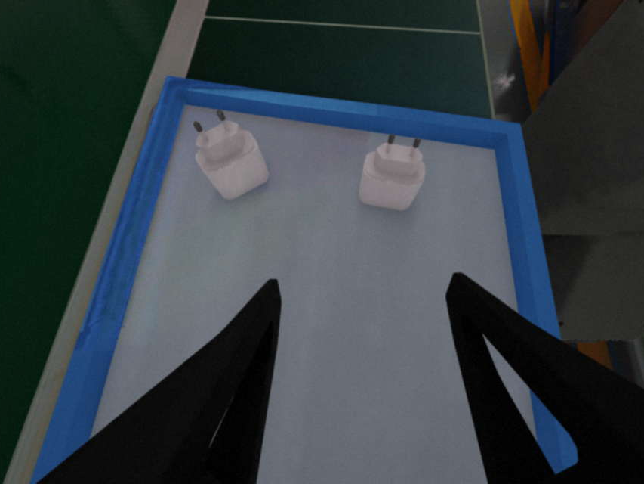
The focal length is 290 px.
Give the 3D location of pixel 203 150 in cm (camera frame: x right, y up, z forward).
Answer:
(-8.7, 6.8, 21.9)

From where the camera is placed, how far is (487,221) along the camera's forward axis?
0.841 feet

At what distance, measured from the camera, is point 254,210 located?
10.62 inches

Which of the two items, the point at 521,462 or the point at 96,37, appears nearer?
the point at 521,462

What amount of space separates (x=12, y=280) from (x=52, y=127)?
0.168 m

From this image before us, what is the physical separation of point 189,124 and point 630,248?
30.74 inches

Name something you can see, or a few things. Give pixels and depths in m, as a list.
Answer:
- white charger (254, 170): 0.254 m

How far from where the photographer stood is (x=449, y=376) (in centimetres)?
21.7

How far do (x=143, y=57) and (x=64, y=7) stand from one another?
150 millimetres

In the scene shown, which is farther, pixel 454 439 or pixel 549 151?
pixel 549 151

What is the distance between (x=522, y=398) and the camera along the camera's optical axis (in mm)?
210

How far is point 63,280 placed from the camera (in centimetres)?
27.0

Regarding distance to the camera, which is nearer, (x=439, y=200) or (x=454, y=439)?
(x=454, y=439)

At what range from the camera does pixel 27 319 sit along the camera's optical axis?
261 mm

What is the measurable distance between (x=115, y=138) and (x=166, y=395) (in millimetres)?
350

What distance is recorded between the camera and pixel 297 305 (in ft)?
0.788

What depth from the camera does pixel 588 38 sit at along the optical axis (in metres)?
0.926

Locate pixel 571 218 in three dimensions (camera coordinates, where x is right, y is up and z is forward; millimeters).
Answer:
(349, 34, 378)
